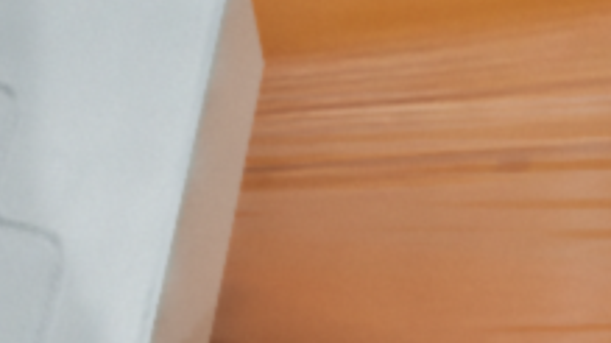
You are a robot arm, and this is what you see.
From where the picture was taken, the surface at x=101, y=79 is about eleven centimetres away.
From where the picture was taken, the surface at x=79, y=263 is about ten centimetres away.
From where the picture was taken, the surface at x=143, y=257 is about ten centimetres away.
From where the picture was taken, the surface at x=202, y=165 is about eleven centimetres away.
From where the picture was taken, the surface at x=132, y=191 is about eleven centimetres away.
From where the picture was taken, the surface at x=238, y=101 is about thirteen centimetres away.
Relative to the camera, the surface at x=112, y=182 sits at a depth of eleven centimetres.
